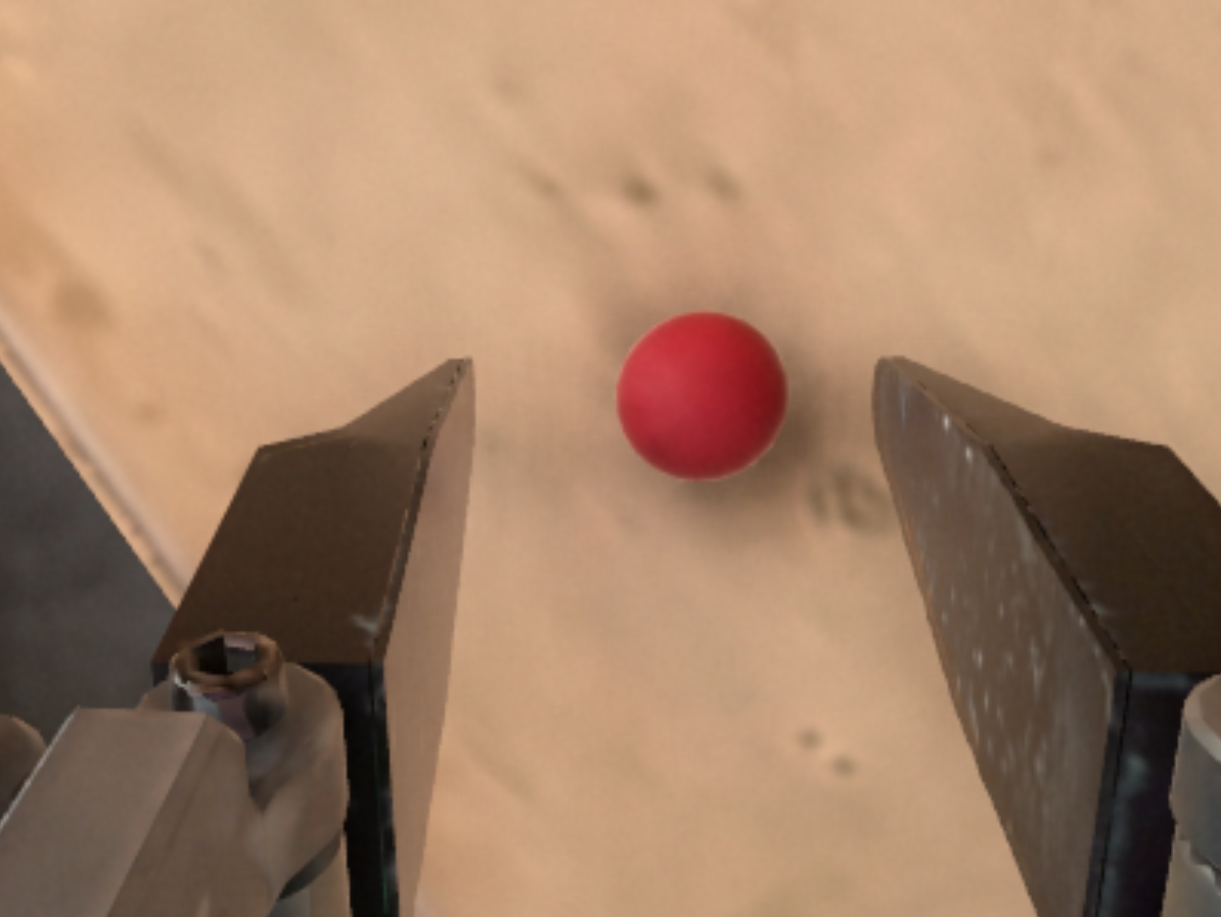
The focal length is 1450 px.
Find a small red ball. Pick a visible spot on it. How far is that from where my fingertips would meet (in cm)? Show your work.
Where the fingertips would meet: pixel (672, 387), depth ≈ 13.1 cm
Small red ball: pixel (737, 394), depth ≈ 12.4 cm
Ahead = object depth - fingertip depth = 12.4 - 13.1 = -0.7 cm
Right of the fingertips ≈ 0.5 cm
Down from the fingertips ≈ 0.0 cm
Distance = √(ahead² + right² + down²) = √((-0.7)² + 0.5² + 0.0²) = 0.9 cm
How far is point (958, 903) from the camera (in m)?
0.146
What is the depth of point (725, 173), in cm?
13.7
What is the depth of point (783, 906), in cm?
14.7
